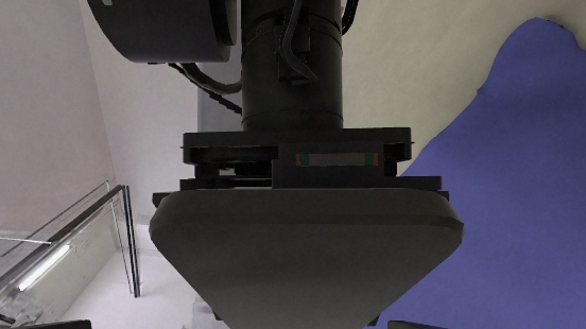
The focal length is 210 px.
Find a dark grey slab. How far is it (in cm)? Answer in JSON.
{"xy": [280, 289], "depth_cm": 7.4}
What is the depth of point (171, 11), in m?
0.101
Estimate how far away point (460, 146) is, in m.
0.212
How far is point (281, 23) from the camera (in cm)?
10.3
